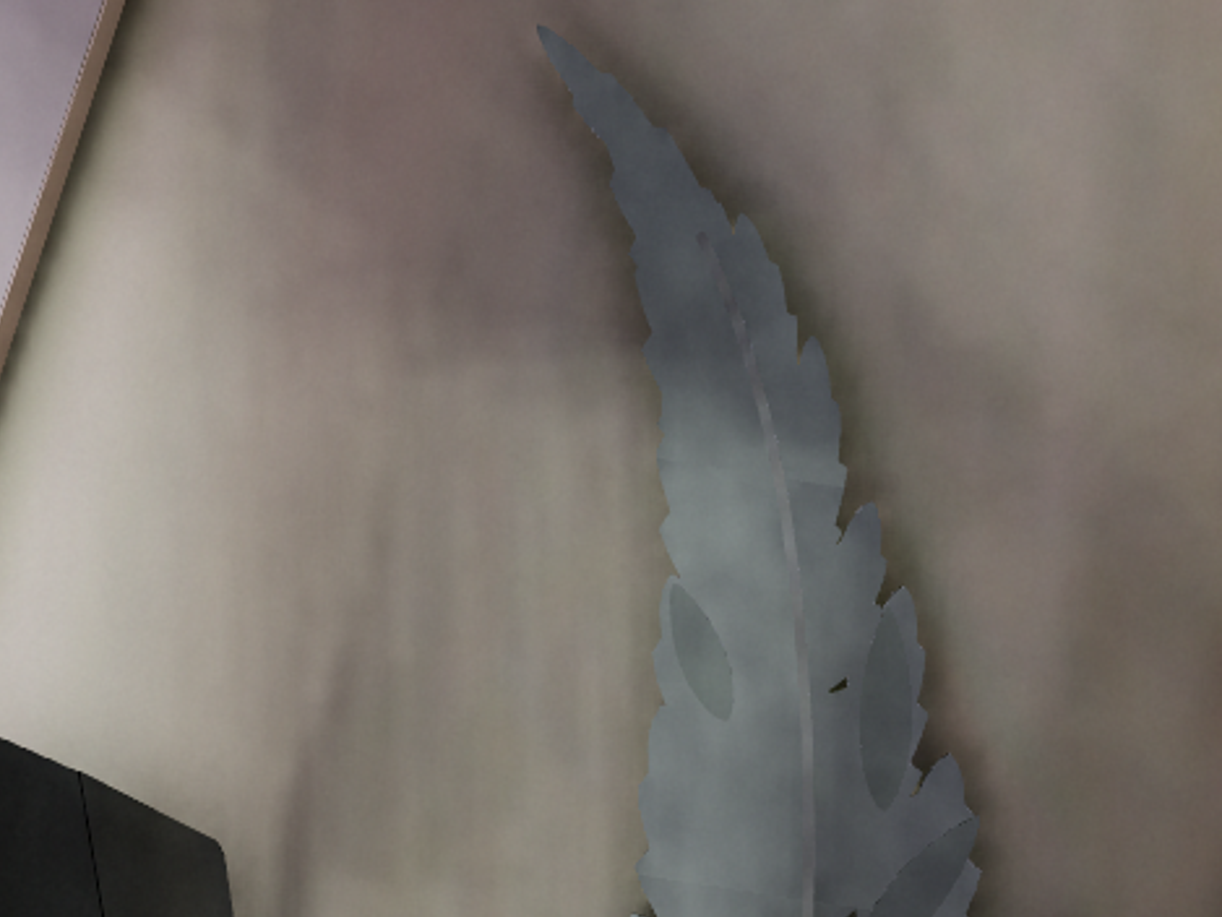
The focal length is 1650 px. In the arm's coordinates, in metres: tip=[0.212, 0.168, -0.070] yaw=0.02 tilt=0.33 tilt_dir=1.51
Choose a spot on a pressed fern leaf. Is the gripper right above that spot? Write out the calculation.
Pressed fern leaf: pixel (811, 795)
Where the gripper would land: (867, 773)
Error right in the picture ~ -0.004 m
Error up in the picture ~ -0.002 m
Picture right, in the arm's axes = (cos(yaw), sin(yaw)) = (cos(0.02), sin(0.02)) = (1.000, 0.020)
Picture up, in the arm's axes = (-sin(yaw), cos(yaw)) = (-0.020, 1.000)
Move = error right * picture right + error up * picture up = -0.004 * (1.000, 0.020) + (-0.002) * (-0.020, 1.000) = (-0.004, -0.002) m
Target = tip + move = (0.212, 0.168) + (-0.004, -0.002) = (0.208, 0.166) m
Length of the move = sqrt((-0.004)**2 + (-0.002)**2) = 0.004 m
Lined up (within 0.02 m)? 0.004 < 0.02, so yes
